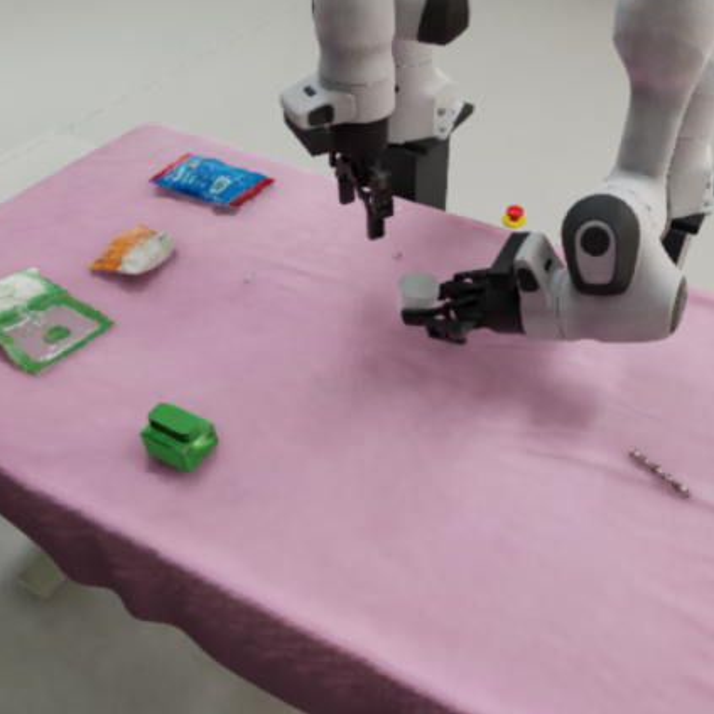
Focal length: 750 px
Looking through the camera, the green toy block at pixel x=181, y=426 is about 859 millimeters away.
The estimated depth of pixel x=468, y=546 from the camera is 795 millimeters.
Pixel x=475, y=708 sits 672 millimeters from the camera.
